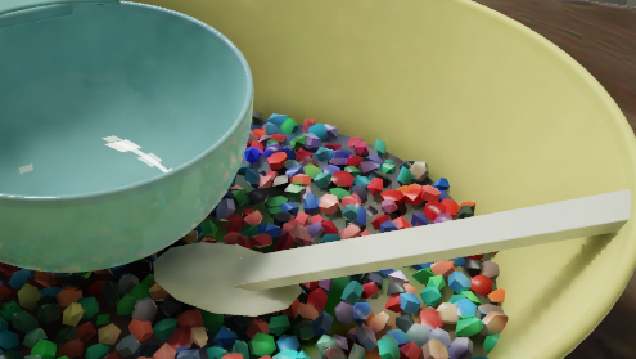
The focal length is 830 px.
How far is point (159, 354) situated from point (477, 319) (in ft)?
0.23

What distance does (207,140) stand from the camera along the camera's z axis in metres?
0.21

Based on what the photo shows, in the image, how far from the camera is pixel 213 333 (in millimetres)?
187

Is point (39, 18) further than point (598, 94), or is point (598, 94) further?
point (39, 18)

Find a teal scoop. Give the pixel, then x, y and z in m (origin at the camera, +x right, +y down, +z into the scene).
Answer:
(54, 143), at (-0.070, -0.010, 0.219)

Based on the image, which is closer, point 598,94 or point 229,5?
point 598,94

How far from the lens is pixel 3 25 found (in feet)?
0.68

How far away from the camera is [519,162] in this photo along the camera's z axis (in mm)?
211

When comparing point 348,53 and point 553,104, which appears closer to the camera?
point 553,104

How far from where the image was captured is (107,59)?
0.22 m

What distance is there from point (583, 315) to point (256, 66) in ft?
0.48

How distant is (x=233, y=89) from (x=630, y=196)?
0.10 meters

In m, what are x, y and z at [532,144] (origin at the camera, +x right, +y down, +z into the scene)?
(0.053, -0.009, 0.208)

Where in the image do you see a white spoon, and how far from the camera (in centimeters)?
(217, 274), 18.4 centimeters

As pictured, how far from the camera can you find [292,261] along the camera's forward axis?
18.2 centimetres

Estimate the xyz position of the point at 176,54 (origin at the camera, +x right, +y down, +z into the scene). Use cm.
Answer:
(-3.7, -3.3, 21.9)

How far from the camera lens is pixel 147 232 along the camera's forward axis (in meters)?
0.17

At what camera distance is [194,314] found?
186 mm

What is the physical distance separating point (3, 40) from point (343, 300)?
0.11 metres
